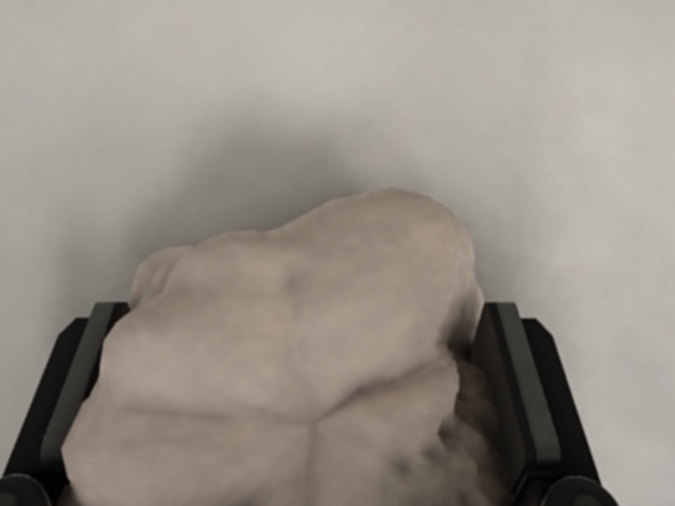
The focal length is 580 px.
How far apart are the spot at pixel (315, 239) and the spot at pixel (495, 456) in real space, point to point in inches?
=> The distance is about 2.1 inches.
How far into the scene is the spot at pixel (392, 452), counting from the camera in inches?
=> It's roughly 4.0 inches from the lens.
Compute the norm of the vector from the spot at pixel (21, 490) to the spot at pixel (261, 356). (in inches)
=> It's about 1.7 inches.
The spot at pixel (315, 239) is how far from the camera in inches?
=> About 4.5 inches from the camera.
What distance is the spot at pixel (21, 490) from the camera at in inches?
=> It's roughly 3.8 inches from the lens.
